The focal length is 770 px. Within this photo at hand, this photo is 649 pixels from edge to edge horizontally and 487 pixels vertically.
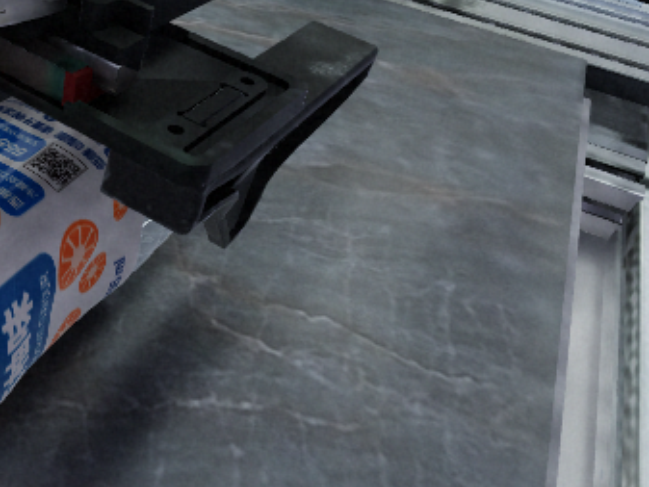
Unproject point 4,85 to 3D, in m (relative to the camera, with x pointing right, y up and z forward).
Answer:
(-0.065, 0.032, 0.145)

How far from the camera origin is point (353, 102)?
0.389 m

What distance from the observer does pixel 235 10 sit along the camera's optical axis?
0.429 m

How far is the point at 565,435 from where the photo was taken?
0.352 m

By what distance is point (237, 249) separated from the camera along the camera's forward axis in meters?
0.293

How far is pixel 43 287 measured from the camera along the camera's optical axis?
18.7 centimetres

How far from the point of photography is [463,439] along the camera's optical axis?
0.858 ft

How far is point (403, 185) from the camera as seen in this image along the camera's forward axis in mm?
351

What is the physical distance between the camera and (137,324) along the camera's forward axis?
0.252 m

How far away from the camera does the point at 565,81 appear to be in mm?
457

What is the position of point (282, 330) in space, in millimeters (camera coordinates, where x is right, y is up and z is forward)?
(-18, -29, 271)

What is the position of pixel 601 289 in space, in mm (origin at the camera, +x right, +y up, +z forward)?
(123, -22, 428)
